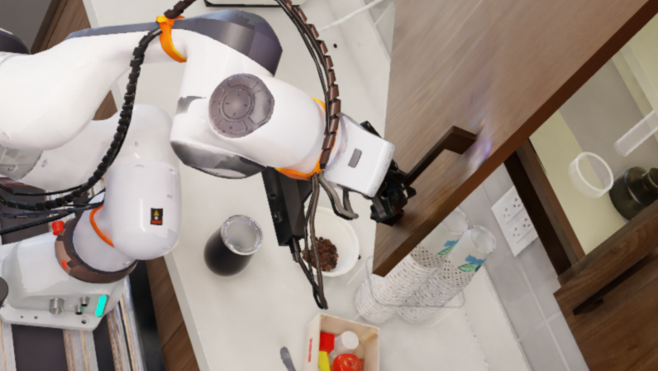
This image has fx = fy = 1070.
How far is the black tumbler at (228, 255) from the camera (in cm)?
198.1
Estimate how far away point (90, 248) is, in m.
1.691
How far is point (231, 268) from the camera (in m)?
1.963
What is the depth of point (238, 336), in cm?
195.7
